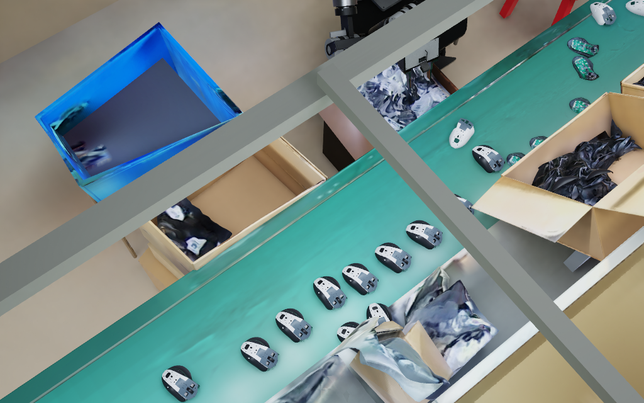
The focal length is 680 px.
Comparing how far the computer mouse at column 357, row 276 and the spot at pixel column 22, row 380 are from the camera, the farther is the spot at pixel column 22, row 380.
The distance from the camera to the spot at pixel column 219, row 335 is 204 centimetres.
Seen from the camera, the spot at pixel column 357, row 210 lies at a depth of 222 centimetres.
